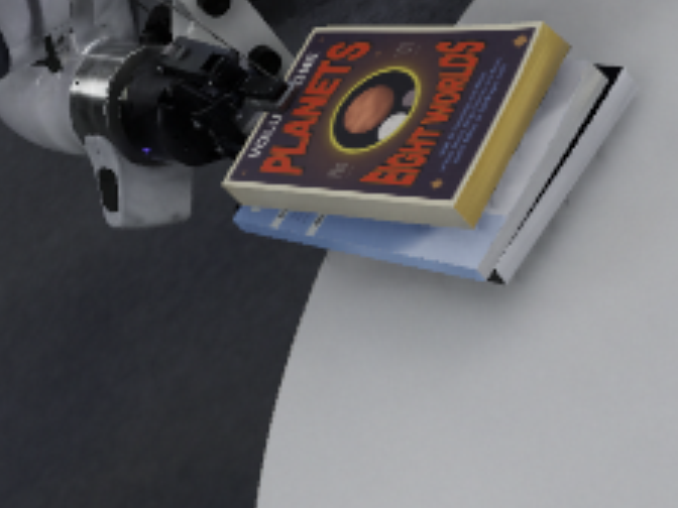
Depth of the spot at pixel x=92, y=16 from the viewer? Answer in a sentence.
Measured from the camera, the spot at pixel x=92, y=16 is 1417 millimetres away.
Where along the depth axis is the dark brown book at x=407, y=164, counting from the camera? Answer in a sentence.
The camera is separated from the dark brown book at x=407, y=164 by 1147 millimetres.
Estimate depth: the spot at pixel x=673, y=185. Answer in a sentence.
The depth of the spot at pixel x=673, y=185 is 1101 millimetres.
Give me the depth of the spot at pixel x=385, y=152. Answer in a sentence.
The camera sees the spot at pixel x=385, y=152 at a depth of 1165 millimetres.
